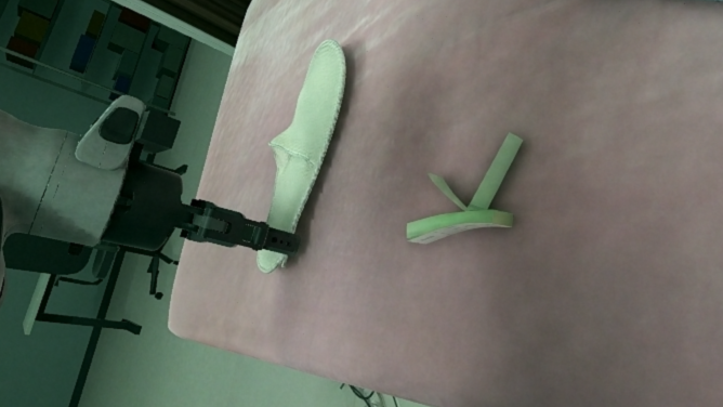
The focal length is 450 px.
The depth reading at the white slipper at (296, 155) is 50.5 cm.
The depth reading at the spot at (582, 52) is 26.6 cm.
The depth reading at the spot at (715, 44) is 20.7 cm.
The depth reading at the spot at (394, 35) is 45.0 cm.
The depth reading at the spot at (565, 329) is 23.0 cm.
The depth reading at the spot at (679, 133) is 21.0 cm.
